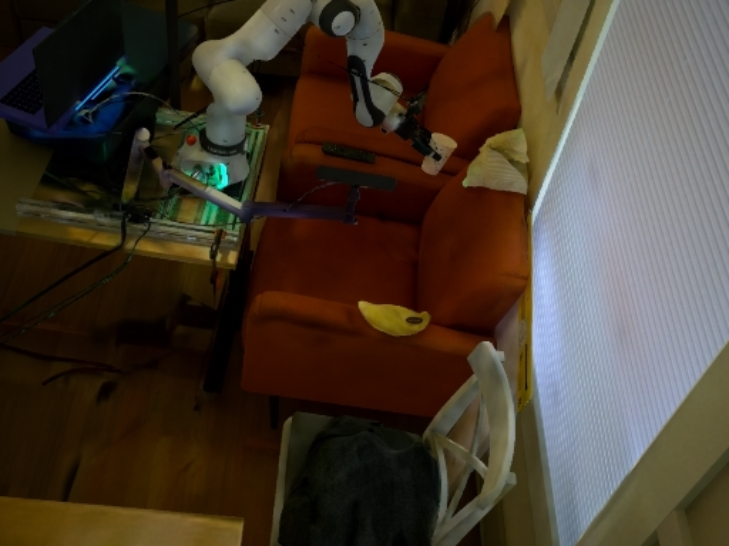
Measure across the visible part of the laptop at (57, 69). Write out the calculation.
True span ≈ 44.8 cm
Edge pixels: (7, 119), (120, 9)
Apparent span = √((120 − 7)² + (119 − 9)²) = 158 px
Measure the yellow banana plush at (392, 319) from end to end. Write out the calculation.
True span ≈ 18.0 cm
Edge pixels: (361, 313), (425, 326)
Apparent span = √((425 − 361)² + (326 − 313)²) = 65 px
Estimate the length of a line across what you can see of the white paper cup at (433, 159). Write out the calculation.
True span ≈ 13.3 cm
Edge pixels: (427, 173), (446, 136)
Apparent span = √((446 − 427)² + (173 − 136)²) = 42 px
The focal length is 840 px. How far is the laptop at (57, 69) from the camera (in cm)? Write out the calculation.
Depth = focal length × true span ÷ apparent span = 840 × 44.8 ÷ 158 = 238.2 cm
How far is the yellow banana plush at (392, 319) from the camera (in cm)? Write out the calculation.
Depth = focal length × true span ÷ apparent span = 840 × 18.0 ÷ 65 = 232.6 cm
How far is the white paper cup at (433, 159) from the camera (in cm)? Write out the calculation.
Depth = focal length × true span ÷ apparent span = 840 × 13.3 ÷ 42 = 266.0 cm
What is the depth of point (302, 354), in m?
2.463
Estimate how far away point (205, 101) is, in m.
3.963
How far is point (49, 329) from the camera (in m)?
3.026
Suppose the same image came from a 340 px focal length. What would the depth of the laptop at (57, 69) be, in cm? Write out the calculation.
Depth = focal length × true span ÷ apparent span = 340 × 44.8 ÷ 158 = 96.4 cm
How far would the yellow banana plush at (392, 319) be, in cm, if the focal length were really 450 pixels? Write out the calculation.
Depth = focal length × true span ÷ apparent span = 450 × 18.0 ÷ 65 = 124.6 cm
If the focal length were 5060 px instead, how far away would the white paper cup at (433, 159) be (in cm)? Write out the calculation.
Depth = focal length × true span ÷ apparent span = 5060 × 13.3 ÷ 42 = 1602.3 cm
